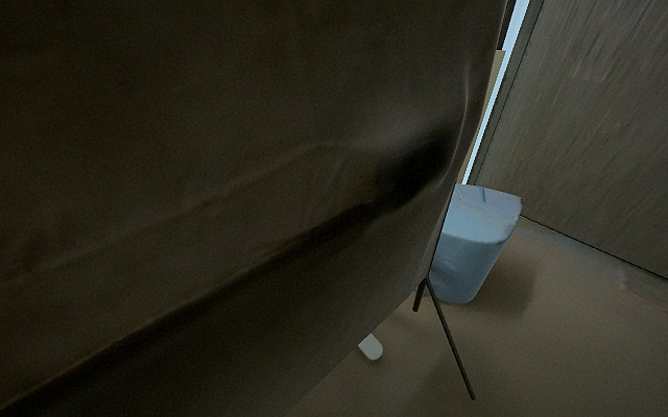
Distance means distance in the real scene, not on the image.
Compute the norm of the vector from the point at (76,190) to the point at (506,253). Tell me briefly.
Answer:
Roughly 153.9 cm.
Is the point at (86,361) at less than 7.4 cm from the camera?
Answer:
no
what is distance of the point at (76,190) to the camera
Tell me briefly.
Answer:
Roughly 13.0 cm from the viewpoint.
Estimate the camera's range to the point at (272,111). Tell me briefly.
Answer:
Roughly 17.2 cm.
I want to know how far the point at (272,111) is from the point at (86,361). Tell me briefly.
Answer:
That's roughly 21.4 cm.
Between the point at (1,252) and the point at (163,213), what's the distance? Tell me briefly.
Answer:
The distance is about 7.0 cm.
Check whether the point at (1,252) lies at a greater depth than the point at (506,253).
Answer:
no
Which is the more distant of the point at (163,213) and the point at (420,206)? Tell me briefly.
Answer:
The farther one is the point at (420,206).
